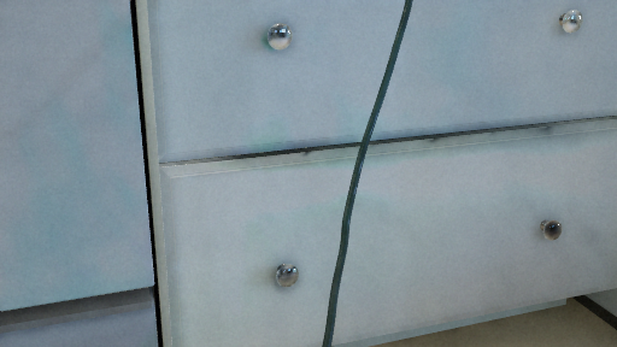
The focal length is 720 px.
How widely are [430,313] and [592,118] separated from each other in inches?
14.93

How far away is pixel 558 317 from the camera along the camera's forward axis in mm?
1297

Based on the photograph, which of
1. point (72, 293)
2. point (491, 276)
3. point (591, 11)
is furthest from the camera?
point (491, 276)

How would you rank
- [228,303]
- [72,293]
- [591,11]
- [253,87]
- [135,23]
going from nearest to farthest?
[135,23]
[72,293]
[253,87]
[228,303]
[591,11]

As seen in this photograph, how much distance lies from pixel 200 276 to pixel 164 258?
3.39 inches

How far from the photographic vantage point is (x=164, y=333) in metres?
0.87

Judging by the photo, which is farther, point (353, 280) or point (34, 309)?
point (353, 280)

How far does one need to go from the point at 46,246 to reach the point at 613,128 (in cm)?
81.3

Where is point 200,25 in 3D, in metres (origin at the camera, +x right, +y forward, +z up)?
(-0.124, 0.826, 0.169)

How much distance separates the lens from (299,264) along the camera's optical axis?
95.9 centimetres

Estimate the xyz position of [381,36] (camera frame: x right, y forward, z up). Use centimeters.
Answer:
(9.2, 90.9, 17.3)

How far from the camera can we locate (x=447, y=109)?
97.9 cm

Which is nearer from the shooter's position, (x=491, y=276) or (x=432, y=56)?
(x=432, y=56)

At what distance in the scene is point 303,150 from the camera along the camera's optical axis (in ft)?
3.04

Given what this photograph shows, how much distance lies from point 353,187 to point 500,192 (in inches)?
18.25

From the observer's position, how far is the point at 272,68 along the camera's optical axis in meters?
0.87

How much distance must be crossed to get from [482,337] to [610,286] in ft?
0.74

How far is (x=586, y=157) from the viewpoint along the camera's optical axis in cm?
107.6

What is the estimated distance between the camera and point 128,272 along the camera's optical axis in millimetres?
814

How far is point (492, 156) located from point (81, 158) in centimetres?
56.2

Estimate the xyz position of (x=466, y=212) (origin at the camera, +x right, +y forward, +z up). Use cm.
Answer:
(22.7, 103.0, -5.6)

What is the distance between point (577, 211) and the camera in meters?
1.10

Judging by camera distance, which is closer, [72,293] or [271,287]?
[72,293]
